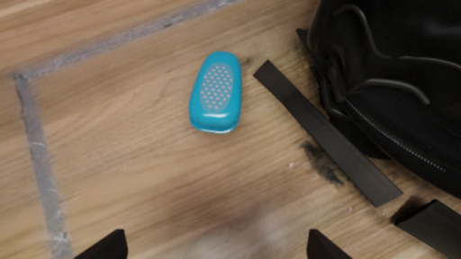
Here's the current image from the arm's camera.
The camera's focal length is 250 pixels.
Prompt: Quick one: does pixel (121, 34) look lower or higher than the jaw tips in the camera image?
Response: Higher.

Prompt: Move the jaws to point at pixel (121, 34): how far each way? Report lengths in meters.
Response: Left 0.131 m, up 0.077 m.

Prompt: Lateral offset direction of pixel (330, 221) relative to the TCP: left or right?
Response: Right.

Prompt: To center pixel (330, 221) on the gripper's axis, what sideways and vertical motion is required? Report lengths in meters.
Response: Right 0.109 m, down 0.098 m.

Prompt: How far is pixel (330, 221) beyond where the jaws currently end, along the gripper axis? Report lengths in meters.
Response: 0.117 m.

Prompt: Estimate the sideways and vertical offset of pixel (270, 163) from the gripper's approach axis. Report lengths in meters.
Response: Right 0.049 m, down 0.050 m.

